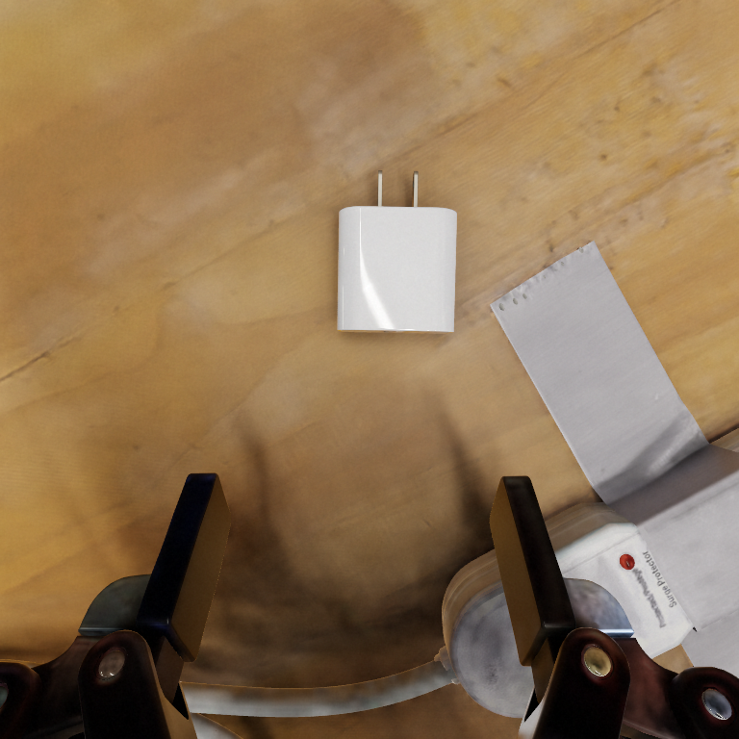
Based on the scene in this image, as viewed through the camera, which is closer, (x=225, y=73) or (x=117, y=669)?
(x=117, y=669)

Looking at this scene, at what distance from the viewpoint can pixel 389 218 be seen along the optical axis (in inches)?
6.37

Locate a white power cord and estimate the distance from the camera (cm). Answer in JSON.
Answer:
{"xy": [276, 702], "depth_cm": 17.5}

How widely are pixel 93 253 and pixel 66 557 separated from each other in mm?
124

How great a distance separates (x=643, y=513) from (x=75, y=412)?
0.718ft

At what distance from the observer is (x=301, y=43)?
0.610 feet

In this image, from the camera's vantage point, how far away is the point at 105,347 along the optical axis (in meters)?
0.192

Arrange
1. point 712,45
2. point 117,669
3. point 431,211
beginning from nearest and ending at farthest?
point 117,669, point 431,211, point 712,45

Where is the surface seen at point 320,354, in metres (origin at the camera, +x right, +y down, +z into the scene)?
(-0.019, -0.006, 0.192)

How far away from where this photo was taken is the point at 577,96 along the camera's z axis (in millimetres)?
186

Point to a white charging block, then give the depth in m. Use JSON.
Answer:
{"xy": [409, 277], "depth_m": 0.163}

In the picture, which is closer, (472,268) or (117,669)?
(117,669)

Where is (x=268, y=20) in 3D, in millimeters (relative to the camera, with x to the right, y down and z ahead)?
(-39, -134, 186)

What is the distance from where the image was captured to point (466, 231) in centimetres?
18.9

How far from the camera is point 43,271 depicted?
0.191m

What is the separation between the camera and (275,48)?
186 millimetres

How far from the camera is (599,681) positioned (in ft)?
0.276

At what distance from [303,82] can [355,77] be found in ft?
0.066

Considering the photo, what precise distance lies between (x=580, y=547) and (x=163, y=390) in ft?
0.548
